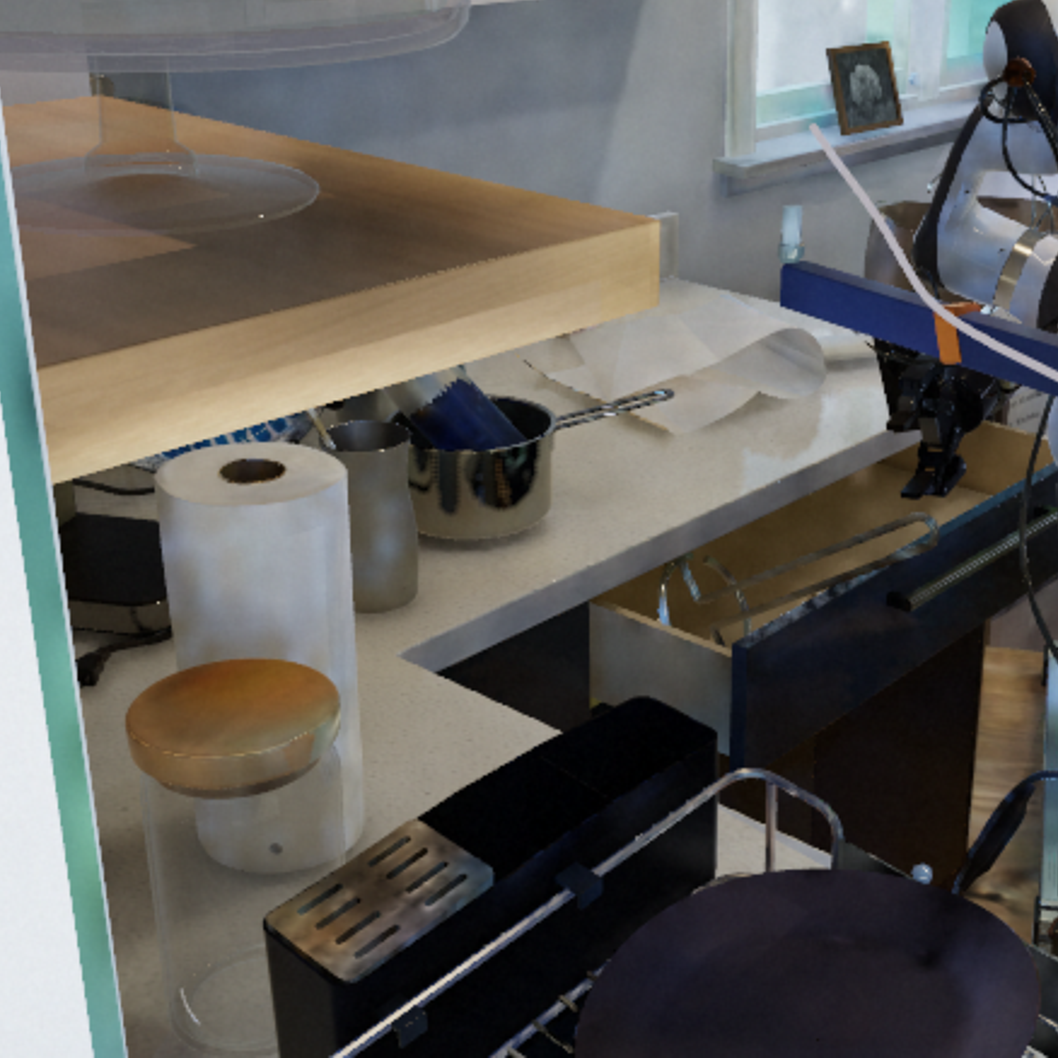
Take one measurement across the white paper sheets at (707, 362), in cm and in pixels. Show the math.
Physical size ≈ 29.8 cm
Opposite edges: (587, 395), (811, 335)
Size in pixels = √((811 - 587)² + (395 - 335)²) = 232 px
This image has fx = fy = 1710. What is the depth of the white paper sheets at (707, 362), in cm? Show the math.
Distance from the camera = focal length · physical size / size in pixels = 1710 · 29.8 / 232 = 219.6 cm
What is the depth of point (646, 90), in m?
2.558
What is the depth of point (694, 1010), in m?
0.870
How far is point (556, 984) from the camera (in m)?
0.925
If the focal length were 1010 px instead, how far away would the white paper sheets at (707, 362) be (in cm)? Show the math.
Distance from the camera = focal length · physical size / size in pixels = 1010 · 29.8 / 232 = 129.7 cm
